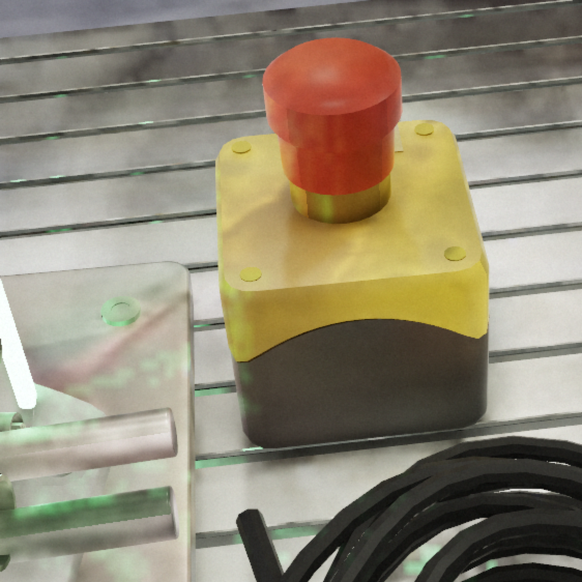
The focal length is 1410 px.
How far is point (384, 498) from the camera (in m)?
0.36
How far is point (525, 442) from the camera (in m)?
0.37
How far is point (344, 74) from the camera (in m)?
0.37
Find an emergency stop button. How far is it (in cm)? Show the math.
Pixel: (366, 324)
Edge pixels: (328, 38), (371, 437)
Size in pixels = √((371 − 328)² + (437 − 38)²) = 401 px
Physical size ≈ 11.5 cm
Depth = focal length × physical size / size in pixels = 1410 × 11.5 / 401 = 40.4 cm
